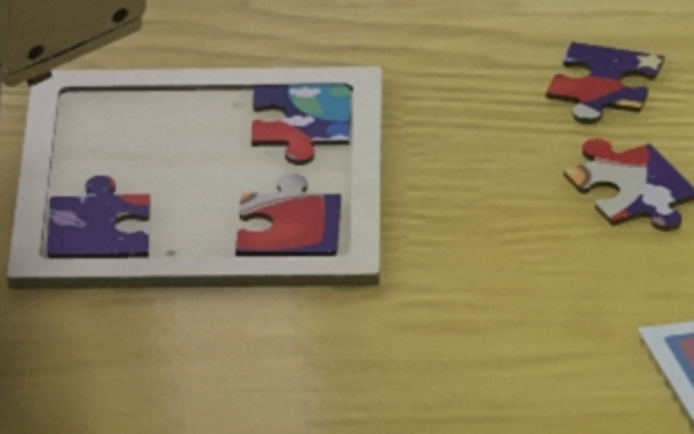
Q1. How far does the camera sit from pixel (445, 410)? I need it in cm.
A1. 130 cm

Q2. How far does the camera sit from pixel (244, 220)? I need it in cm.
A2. 137 cm

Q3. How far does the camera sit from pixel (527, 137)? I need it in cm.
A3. 141 cm

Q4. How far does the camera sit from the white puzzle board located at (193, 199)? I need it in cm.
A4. 138 cm

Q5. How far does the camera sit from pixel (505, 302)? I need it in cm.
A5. 134 cm

